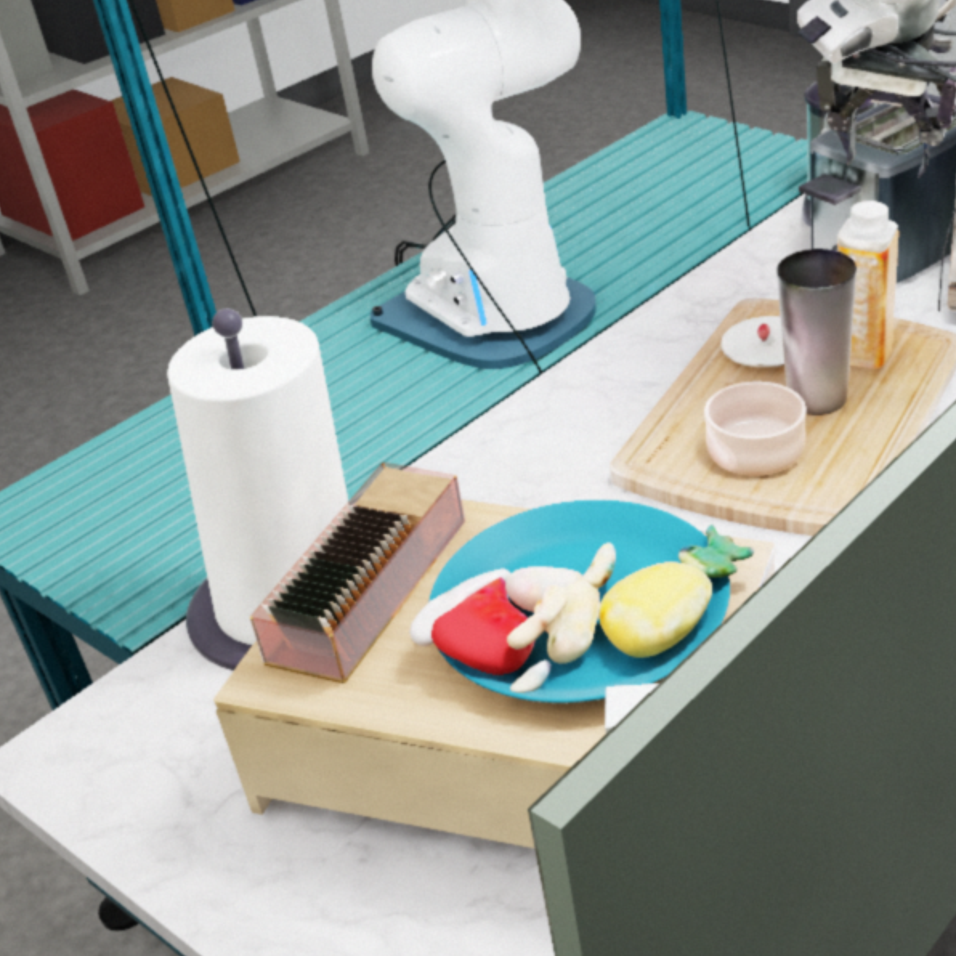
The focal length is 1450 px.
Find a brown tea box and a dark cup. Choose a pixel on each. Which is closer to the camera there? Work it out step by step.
Brown tea box: pixel (345, 655), depth: about 117.6 cm
Dark cup: pixel (806, 334), depth: about 158.3 cm
Depths: 117.6 < 158.3
Answer: brown tea box
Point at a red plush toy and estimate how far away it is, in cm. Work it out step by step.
Position in the image: (477, 619)
Opposite edges: (437, 646), (522, 612)
Apparent span = sqrt((522 - 437)^2 + (646 - 612)^2) = 92 px
True span: about 7.8 cm
Depth = focal length * true span / apparent span = 1450 * 7.8 / 92 = 122.9 cm
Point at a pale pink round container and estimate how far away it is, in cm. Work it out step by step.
Position in the image: (745, 440)
Opposite edges: (706, 429), (805, 429)
Apparent span = 805 - 706 = 99 px
True span: about 10.6 cm
Depth = focal length * true span / apparent span = 1450 * 10.6 / 99 = 155.3 cm
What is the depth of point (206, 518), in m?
1.333
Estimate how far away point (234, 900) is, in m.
1.182
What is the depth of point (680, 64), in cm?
237.3
